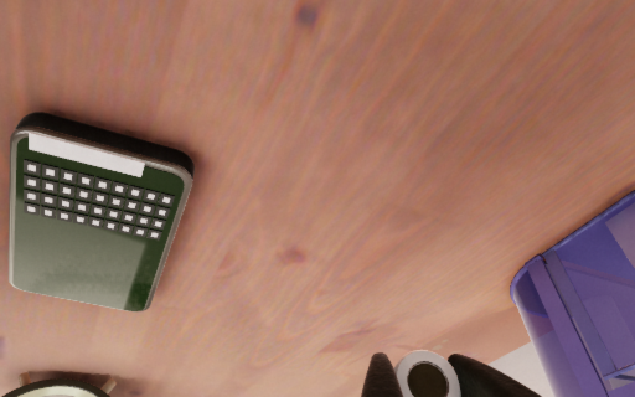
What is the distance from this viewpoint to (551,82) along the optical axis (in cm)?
14.0

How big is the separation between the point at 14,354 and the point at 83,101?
0.696 ft

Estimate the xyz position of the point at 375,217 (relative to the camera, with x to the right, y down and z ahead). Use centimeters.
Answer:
(2.5, 0.8, 18.6)

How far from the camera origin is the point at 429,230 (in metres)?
0.196

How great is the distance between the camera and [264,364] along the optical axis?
29.9cm

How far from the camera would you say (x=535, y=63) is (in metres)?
0.134

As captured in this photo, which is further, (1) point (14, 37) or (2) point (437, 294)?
(2) point (437, 294)

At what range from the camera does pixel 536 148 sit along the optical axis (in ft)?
0.530

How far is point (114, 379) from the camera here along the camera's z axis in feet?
0.993

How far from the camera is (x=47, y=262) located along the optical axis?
0.579 ft

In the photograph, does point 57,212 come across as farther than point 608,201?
No

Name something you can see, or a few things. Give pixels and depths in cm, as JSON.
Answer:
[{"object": "handheld electronic gadget", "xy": [134, 190], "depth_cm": 14.8}]

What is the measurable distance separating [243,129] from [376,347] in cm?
20.0

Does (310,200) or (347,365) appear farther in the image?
(347,365)

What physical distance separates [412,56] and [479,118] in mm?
37

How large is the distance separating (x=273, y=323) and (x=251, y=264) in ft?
0.206

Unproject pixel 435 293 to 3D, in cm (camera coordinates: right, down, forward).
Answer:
(6.6, 5.3, 24.0)

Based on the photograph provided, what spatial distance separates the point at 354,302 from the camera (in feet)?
0.791
